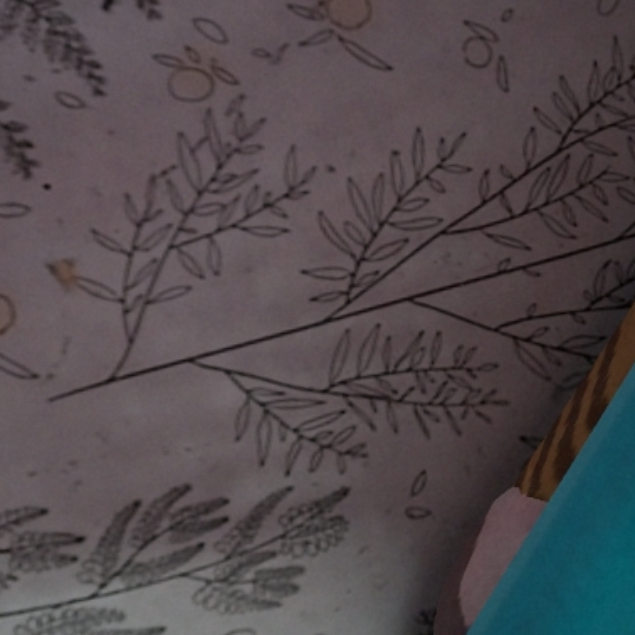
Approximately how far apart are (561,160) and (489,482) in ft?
0.213

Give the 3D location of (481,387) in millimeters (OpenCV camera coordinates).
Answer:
(32, 13, 177)

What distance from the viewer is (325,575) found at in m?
0.169

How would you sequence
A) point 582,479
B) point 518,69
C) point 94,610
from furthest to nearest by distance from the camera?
1. point 518,69
2. point 94,610
3. point 582,479

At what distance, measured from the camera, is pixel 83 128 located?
6.65 inches

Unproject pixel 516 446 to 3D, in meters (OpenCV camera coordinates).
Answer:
(0.039, 0.025, 0.177)

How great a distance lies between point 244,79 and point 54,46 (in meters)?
0.035

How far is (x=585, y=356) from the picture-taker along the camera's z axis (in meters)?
0.181

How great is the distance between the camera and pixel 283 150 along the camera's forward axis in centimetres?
17.4

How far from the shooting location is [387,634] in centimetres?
17.0

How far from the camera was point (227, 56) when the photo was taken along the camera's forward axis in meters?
0.174

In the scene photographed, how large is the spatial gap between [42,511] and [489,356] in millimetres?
88

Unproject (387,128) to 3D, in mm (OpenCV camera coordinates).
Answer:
(13, -36, 178)

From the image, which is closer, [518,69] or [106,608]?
[106,608]

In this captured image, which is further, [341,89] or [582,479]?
[341,89]

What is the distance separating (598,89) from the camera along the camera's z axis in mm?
186

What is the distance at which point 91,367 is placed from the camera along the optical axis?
0.543 feet

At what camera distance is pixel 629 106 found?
0.612 ft

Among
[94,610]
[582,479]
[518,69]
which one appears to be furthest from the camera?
[518,69]

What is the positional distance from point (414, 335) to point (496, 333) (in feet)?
0.054

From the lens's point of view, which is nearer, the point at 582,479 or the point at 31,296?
the point at 582,479

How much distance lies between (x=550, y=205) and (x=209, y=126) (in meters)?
0.068

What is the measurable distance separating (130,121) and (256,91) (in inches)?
0.95
